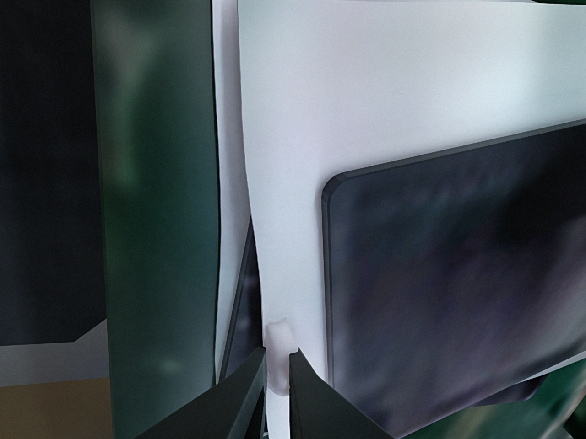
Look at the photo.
In this picture, how far from the camera is the spot at pixel (21, 148)? Answer in millimetres. Reply in plain English.
Seen from the camera, the spot at pixel (21, 148) lies at a depth of 520 millimetres.
How far is the spot at pixel (480, 208) located from the spot at pixel (220, 256)? Answer in millimetres. Reply in plain English.
From the spot at pixel (480, 208) to the spot at pixel (220, 256) it is 96 millimetres.
Range to the spot at pixel (402, 402)? Answer in millimetres. Reply in plain English.
The depth of the spot at pixel (402, 402) is 180 millimetres.
What's the camera depth reading for the spot at pixel (220, 256)? Answer in millimetres. Reply in plain English.
Looking through the camera, the spot at pixel (220, 256) is about 130 millimetres away.
Tell me how far into the scene the spot at pixel (480, 208) sits, measured from the camera. Answer in millimetres. Reply in plain English.
The spot at pixel (480, 208) sits 136 millimetres from the camera.
How far does the spot at pixel (448, 113) lie from the point of view of this shot? Answer in millimetres. Reply in plain English.
The estimated depth of the spot at pixel (448, 113) from the camera is 123 millimetres.
